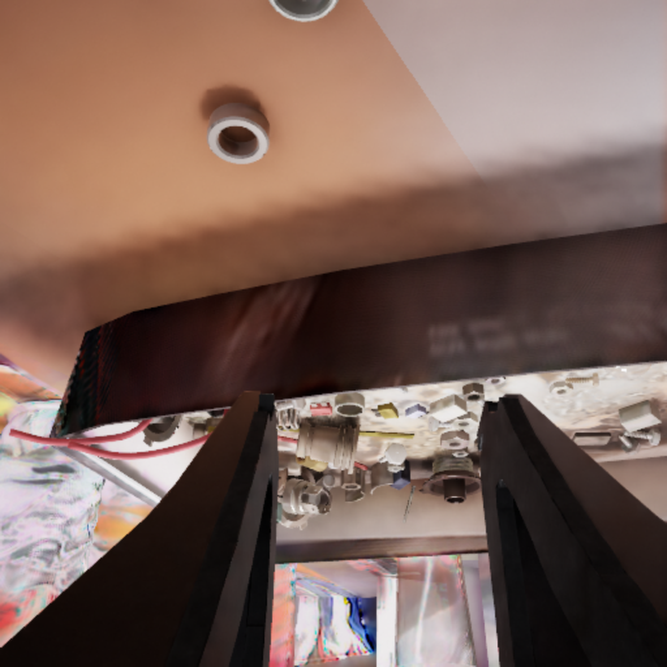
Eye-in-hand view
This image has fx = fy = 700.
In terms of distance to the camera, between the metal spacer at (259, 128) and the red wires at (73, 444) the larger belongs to the red wires.
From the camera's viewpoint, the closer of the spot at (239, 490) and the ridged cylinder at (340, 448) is the spot at (239, 490).
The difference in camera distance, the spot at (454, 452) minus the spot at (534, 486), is 35 cm.
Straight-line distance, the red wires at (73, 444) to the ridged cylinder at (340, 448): 16 cm.
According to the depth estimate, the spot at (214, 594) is 6 cm from the camera.
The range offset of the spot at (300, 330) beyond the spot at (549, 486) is 20 cm.
